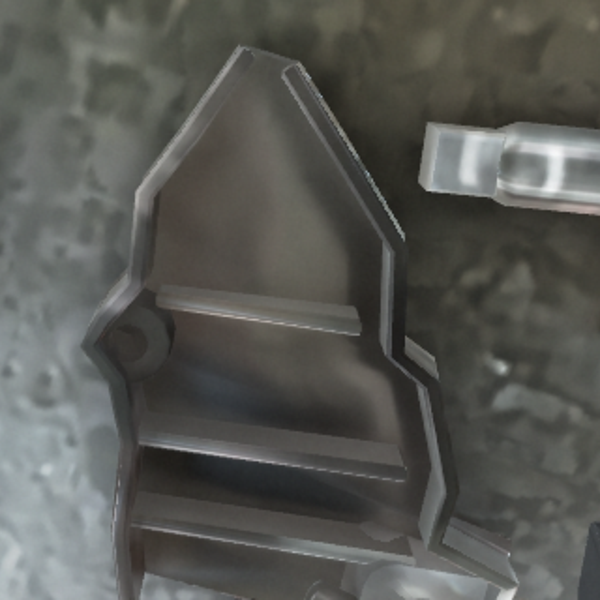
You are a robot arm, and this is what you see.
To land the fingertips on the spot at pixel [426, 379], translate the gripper 31 mm to the right, 2 mm up and 46 mm forward.
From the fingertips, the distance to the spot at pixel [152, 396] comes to 72 mm.
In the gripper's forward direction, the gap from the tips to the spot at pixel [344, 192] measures 68 mm.
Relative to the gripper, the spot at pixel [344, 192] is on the right.
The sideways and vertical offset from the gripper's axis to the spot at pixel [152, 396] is 23 mm to the left and 14 mm down.
